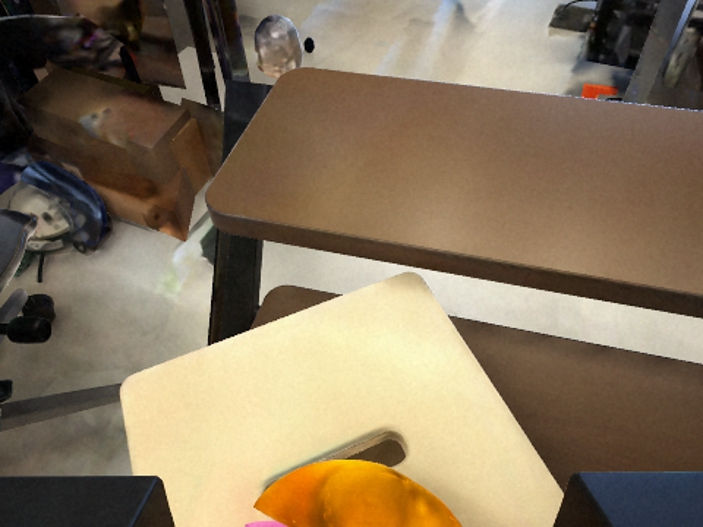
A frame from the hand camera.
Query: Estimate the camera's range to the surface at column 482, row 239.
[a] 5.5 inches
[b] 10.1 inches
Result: [b] 10.1 inches
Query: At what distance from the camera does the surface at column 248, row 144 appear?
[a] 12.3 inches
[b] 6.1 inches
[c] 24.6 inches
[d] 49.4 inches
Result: [a] 12.3 inches
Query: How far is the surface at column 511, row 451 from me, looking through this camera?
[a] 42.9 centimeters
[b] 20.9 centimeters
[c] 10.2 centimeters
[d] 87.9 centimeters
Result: [b] 20.9 centimeters
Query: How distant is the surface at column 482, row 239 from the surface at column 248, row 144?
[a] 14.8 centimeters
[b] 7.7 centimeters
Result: [a] 14.8 centimeters
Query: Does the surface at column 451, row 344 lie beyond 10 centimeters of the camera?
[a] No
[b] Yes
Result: [b] Yes
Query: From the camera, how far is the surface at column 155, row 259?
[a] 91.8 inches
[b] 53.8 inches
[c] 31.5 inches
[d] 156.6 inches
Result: [b] 53.8 inches
